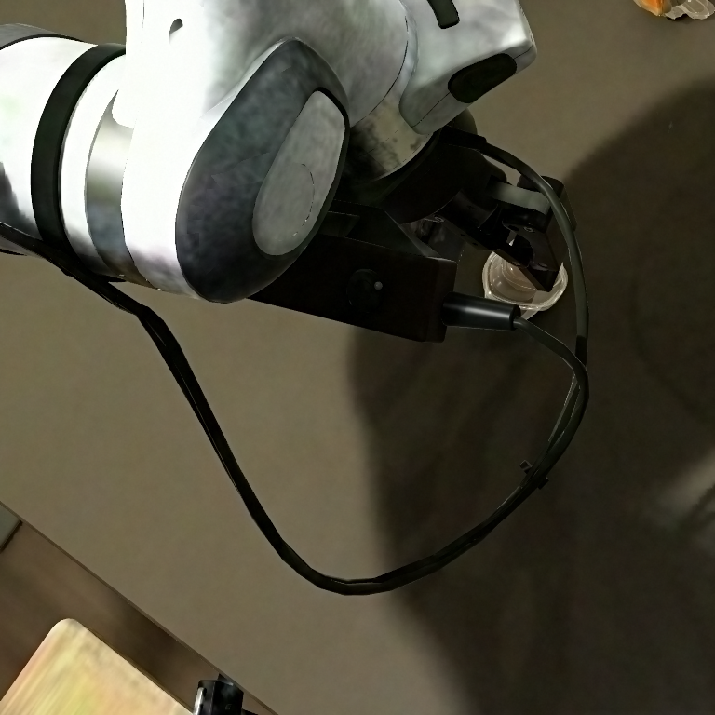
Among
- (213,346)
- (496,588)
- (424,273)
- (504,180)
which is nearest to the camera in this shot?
(424,273)

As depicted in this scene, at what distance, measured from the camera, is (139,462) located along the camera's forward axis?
135.0 centimetres

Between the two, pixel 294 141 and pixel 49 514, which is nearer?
pixel 294 141

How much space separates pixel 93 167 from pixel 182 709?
51.5 cm

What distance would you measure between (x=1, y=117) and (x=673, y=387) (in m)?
0.403

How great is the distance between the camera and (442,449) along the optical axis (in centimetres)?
126.3

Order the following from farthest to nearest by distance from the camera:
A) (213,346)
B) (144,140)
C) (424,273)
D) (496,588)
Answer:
(213,346), (496,588), (424,273), (144,140)

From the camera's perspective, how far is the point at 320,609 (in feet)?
4.138

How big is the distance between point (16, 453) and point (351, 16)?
489mm

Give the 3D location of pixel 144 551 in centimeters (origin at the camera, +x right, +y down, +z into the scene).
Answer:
(-12.0, 10.9, 132.6)

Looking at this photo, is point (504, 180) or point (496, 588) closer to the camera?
point (504, 180)

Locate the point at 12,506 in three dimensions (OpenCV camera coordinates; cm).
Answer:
(-20.2, 8.8, 137.9)

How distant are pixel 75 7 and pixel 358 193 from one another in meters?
0.474

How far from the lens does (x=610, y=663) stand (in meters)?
1.176

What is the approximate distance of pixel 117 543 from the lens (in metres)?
1.336

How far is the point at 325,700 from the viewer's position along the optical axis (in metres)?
1.240

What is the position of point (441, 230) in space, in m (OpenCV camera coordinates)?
(0.044, -0.067, 1.234)

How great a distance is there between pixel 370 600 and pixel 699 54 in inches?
13.61

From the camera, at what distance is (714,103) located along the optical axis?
4.149 ft

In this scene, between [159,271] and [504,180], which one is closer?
[159,271]

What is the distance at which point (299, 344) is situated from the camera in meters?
1.330

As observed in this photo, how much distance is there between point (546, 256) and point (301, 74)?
23.8cm

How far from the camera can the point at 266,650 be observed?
4.157 ft
